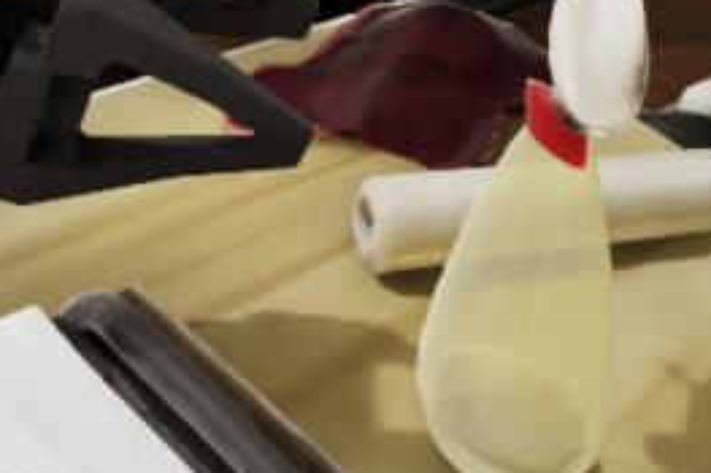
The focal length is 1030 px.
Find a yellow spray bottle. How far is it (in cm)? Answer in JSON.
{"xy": [506, 320], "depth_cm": 35.8}
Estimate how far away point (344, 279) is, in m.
0.471
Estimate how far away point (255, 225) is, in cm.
48.8
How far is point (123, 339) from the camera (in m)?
0.216
